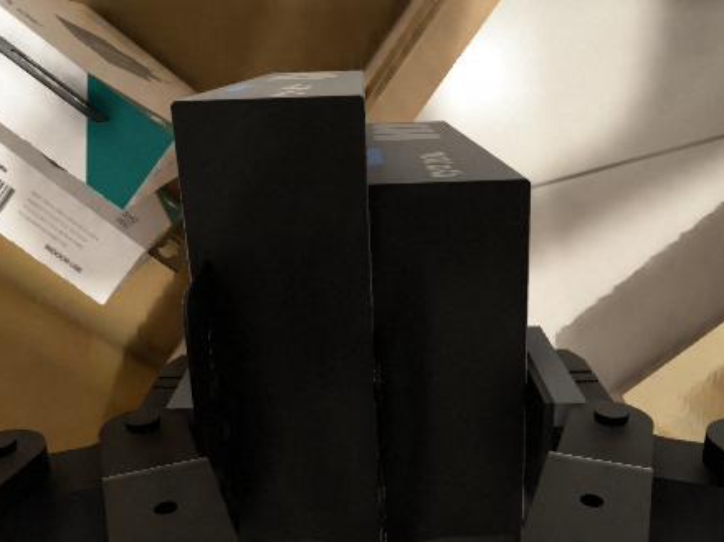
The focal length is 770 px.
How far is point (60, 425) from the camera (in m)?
0.388
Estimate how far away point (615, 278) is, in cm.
49.5
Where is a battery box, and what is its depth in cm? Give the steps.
Pixel: (438, 468)
Opposite edges: (373, 337), (527, 332)
Size in pixels = sqrt((527 - 373)^2 + (337 - 332)^2) = 154 px
Physical size: about 2.6 cm
Depth = focal length * physical size / size in pixels = 770 * 2.6 / 154 = 13.0 cm
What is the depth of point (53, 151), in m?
0.306
